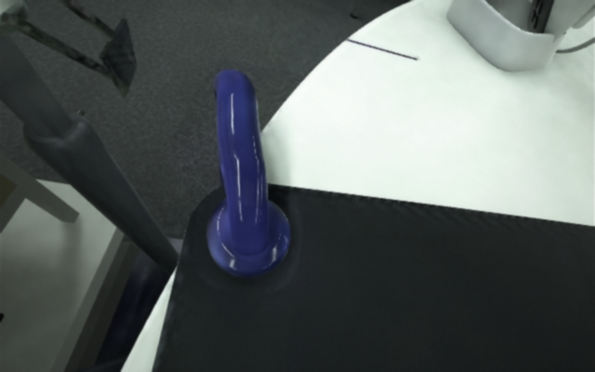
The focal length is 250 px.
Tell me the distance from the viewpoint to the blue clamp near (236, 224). 78 mm.
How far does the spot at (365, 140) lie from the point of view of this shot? 134 mm.
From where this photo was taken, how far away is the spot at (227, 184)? 79 mm.
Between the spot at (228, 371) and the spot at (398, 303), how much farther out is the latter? 21 mm.
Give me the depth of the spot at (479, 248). 115 mm.
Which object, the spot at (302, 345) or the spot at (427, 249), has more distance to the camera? The spot at (427, 249).
